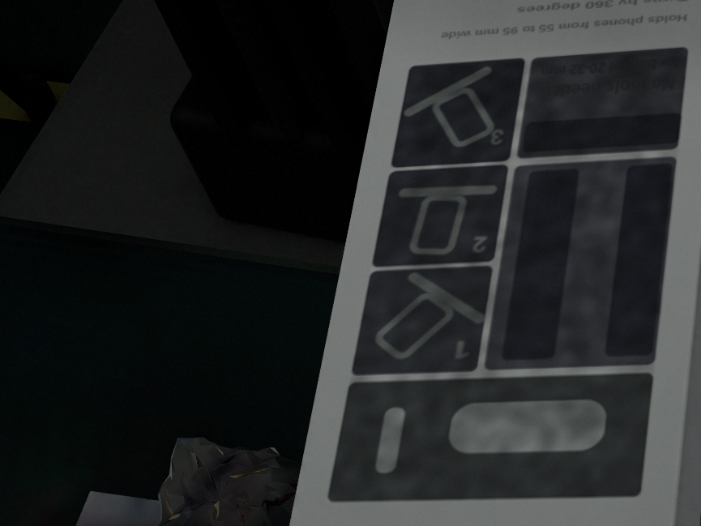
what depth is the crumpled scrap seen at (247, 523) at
Seen from the camera, the crumpled scrap seen at (247, 523) lies at a depth of 64.2 cm.
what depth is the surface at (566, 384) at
Seen from the camera, the surface at (566, 384) lies at a depth of 43.1 cm.
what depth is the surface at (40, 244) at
Seen from the camera, the surface at (40, 244) lies at a depth of 73.8 cm.
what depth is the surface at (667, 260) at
Seen from the camera, the surface at (667, 260) lies at a depth of 44.1 cm.
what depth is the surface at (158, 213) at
Seen from the camera, the surface at (158, 213) lies at a depth of 143.2 cm.
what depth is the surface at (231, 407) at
Seen from the camera, the surface at (231, 407) lies at a depth of 68.1 cm.
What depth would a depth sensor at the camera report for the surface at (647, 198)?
The distance between the lens and the surface at (647, 198) is 45.1 cm.
